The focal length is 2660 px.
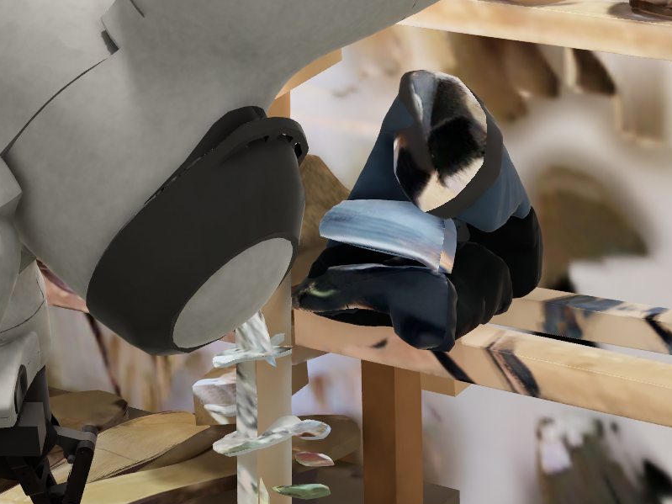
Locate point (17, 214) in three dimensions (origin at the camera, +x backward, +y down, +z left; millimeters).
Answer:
(-1160, -16, 139)

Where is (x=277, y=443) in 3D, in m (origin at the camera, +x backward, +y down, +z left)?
(-1.885, 0.136, 0.041)

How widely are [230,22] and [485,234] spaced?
2.650 feet

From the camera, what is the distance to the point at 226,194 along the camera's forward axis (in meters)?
1.124

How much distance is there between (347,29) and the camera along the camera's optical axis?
45.68 inches

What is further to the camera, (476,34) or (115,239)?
(476,34)

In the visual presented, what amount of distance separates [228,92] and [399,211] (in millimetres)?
694

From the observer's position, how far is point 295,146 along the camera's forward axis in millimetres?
1180

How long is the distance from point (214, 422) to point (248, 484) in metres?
0.050

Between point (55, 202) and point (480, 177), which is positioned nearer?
point (55, 202)

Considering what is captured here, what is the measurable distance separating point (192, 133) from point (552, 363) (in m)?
0.673

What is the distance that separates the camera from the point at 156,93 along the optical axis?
1.139 metres

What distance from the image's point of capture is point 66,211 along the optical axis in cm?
113.8

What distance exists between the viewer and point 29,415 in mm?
1733

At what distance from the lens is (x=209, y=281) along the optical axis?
1.129 metres

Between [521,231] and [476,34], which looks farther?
[521,231]

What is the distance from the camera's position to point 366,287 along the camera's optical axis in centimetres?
181.2
